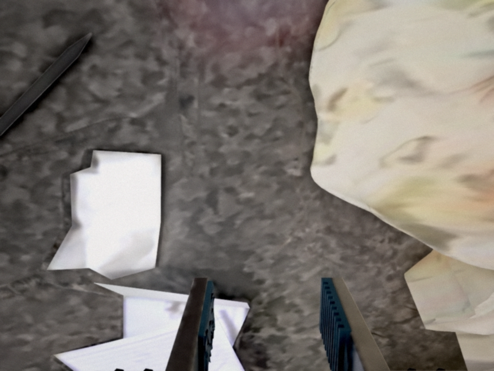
In its own frame, the gripper should go toward the white folded tissue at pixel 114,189 by 107 millimeters left and 10 millimeters up.
In its own frame, the gripper should go toward the white folded paper sheet at pixel 137,321 by 110 millimeters left and 131 millimeters down.
In its own frame, the gripper should go toward the thin dark grey stick by 142 millimeters left and 82 millimeters up.
In its own frame, the gripper should go toward the surface at 28,72 by 149 millimeters left and 93 millimeters up.
In its own frame, the gripper should go toward the surface at 49,344 by 199 millimeters left and 162 millimeters down.
The lateral shift required before the jaws line up with the surface at 191,263 is 55 millimeters left.
Along the camera's viewing axis, the thin dark grey stick is 294 millimeters out.
